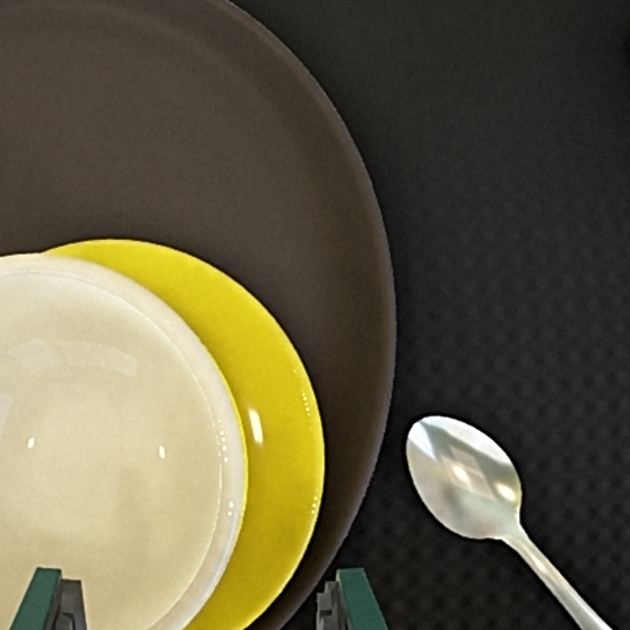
Operator: Which of these is closer to the viewer: the spot at pixel column 59, row 581 or the spot at pixel column 496, row 535?
Robot: Pretty sure it's the spot at pixel column 59, row 581.
Operator: Is the yellow cup at pixel column 38, row 374 in excess of 26 cm from the lens?
Robot: no
Operator: Give me the depth of the spot at pixel column 489, row 510. I need it in cm.
Robot: 19.2 cm, roughly.
Operator: Which of the spot at pixel column 1, row 521 or the spot at pixel column 493, row 171 is the shorter distance from the camera?
Robot: It looks like the spot at pixel column 1, row 521 is nearer.
Operator: what is distance of the spot at pixel column 460, row 169 to the camera
I need it in cm.
Robot: Around 21.3 cm.
